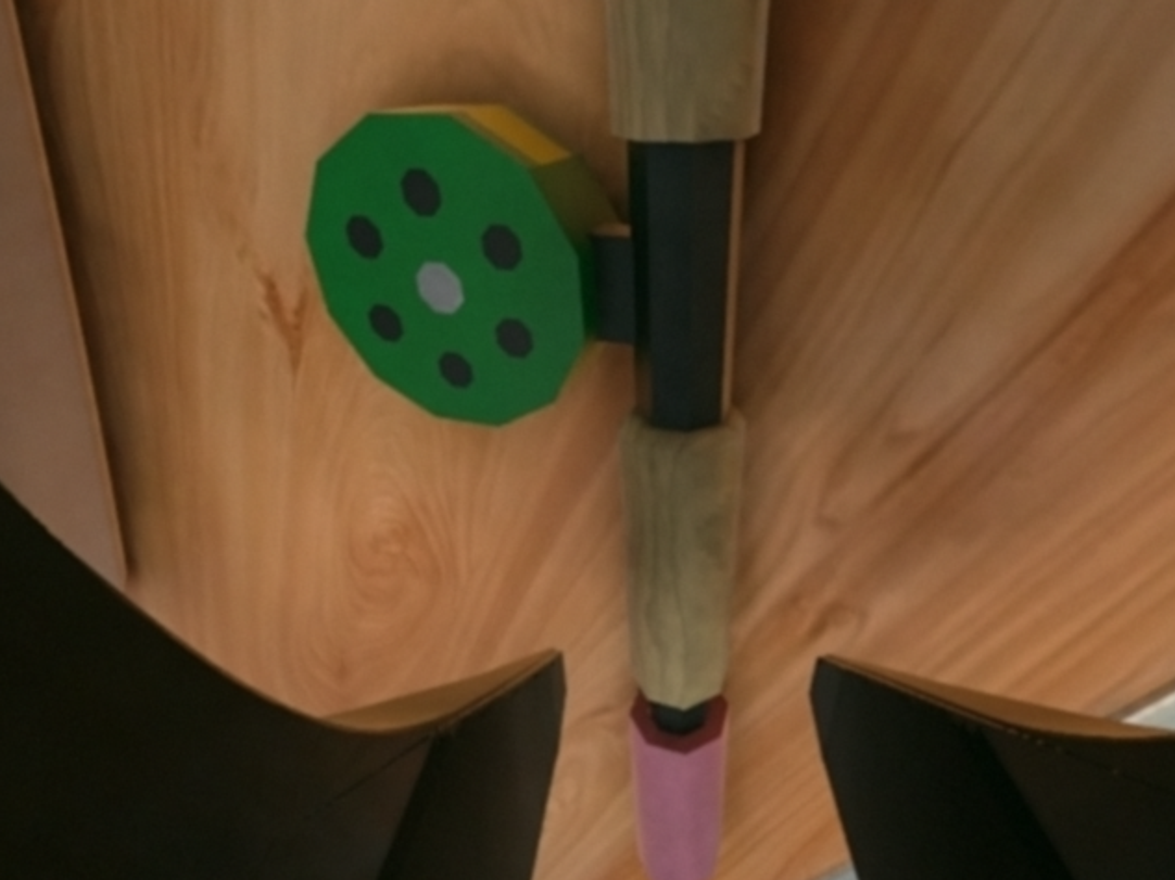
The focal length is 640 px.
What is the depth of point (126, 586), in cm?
24.4
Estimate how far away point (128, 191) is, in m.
0.143
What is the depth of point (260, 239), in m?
0.139
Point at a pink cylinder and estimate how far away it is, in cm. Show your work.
Position in the image: (681, 812)
Opposite edges: (634, 789), (722, 795)
Size in the image = √((722 - 634)² + (795 - 789)²) = 88 px
Real size ≈ 2.4 cm
Depth = focal length × real size / size in the image = 640 × 2.4 / 88 = 17.5 cm
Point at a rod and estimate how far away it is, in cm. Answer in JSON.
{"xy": [438, 288], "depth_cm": 10.7}
